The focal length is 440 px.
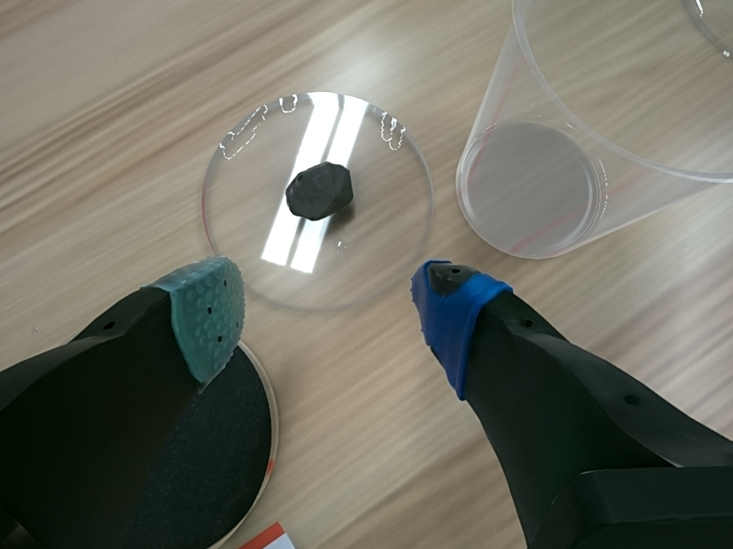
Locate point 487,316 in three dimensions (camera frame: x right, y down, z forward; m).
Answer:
(0.024, 0.008, 0.087)

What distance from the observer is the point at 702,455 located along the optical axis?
4.7 centimetres

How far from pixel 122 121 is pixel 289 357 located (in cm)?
12.3

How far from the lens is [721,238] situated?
0.180 meters

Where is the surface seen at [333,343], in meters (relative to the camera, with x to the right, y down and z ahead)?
(-0.013, 0.027, 0.169)

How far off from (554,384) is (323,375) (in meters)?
0.110

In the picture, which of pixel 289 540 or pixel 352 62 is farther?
pixel 352 62

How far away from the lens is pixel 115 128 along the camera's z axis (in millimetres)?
186

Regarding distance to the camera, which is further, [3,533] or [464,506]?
[464,506]

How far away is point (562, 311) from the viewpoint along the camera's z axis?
0.173 m

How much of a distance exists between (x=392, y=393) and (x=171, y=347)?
0.093m

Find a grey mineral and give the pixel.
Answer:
(306, 191)

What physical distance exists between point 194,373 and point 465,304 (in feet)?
0.205

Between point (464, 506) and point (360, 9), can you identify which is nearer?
point (464, 506)

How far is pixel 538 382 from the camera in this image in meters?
0.073

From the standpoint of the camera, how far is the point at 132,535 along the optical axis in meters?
0.152

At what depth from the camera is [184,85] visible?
0.626 feet

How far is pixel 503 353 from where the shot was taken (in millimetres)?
84
